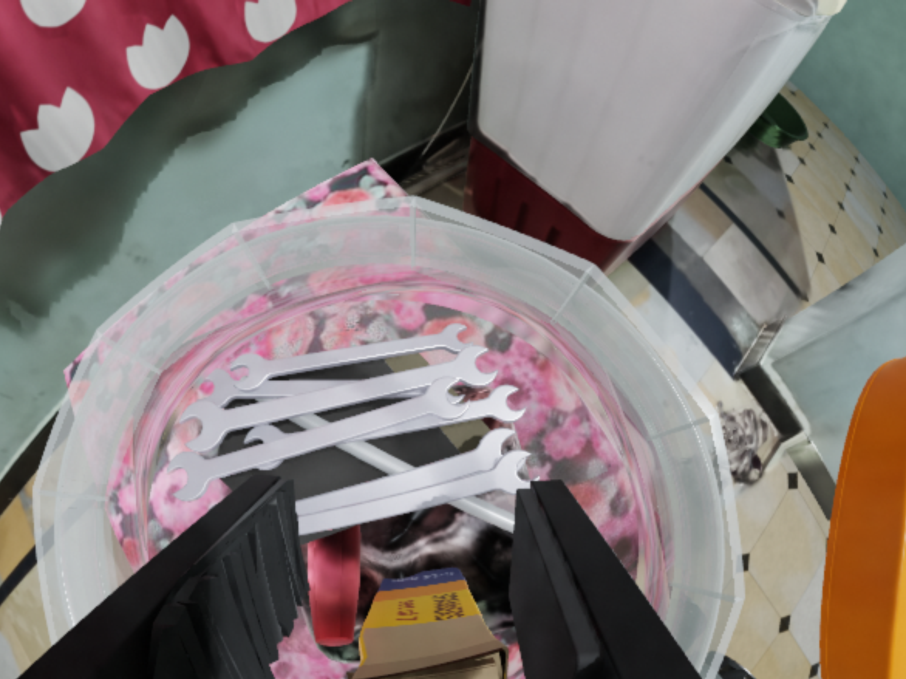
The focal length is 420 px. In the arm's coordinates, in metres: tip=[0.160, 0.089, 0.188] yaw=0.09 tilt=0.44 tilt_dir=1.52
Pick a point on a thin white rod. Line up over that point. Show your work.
Thin white rod: pixel (364, 452)
Spot straight below the gripper: (413, 520)
Gap right in the image ≈ -0.013 m
Gap up in the image ≈ 0.023 m
Image right, in the arm's axes = (cos(yaw), sin(yaw)) = (cos(0.09), sin(0.09)) = (0.996, 0.090)
Image up, in the arm's axes = (-sin(yaw), cos(yaw)) = (-0.090, 0.996)
Move = gap right × image right + gap up × image up = -0.013 × (0.996, 0.090) + 0.023 × (-0.090, 0.996) = (-0.015, 0.022) m
Goal = tip + move = (0.160, 0.089) + (-0.015, 0.022) = (0.145, 0.111) m
Length of the move = √((-0.015)² + 0.022²) = 0.027 m
Already lined up (within 0.02 m)? 0.027 ≥ 0.02, so no
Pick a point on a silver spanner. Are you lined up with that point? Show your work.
Silver spanner: pixel (458, 463)
Spot straight below the gripper: (413, 520)
Gap right in the image ≈ 0.014 m
Gap up in the image ≈ 0.020 m
Image right, in the arm's axes = (cos(yaw), sin(yaw)) = (cos(0.09), sin(0.09)) = (0.996, 0.090)
Image up, in the arm's axes = (-sin(yaw), cos(yaw)) = (-0.090, 0.996)
Move = gap right × image right + gap up × image up = 0.014 × (0.996, 0.090) + 0.020 × (-0.090, 0.996) = (0.012, 0.021) m
Goal = tip + move = (0.160, 0.089) + (0.012, 0.021) = (0.172, 0.110) m
Length of the move = √(0.012² + 0.021²) = 0.024 m
Lined up (within 0.02 m)? 0.024 ≥ 0.02, so no
